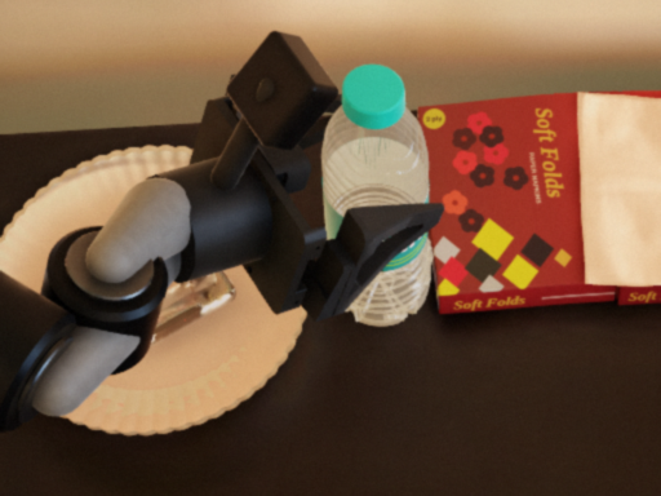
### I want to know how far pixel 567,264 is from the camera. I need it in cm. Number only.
107.6

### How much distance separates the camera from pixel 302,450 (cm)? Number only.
104.4

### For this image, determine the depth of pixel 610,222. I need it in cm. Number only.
108.4

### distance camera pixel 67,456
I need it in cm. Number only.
104.7

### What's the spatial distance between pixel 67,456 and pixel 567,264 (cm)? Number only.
31.3

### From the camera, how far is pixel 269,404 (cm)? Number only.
105.9

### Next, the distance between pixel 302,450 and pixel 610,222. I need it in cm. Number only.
22.8

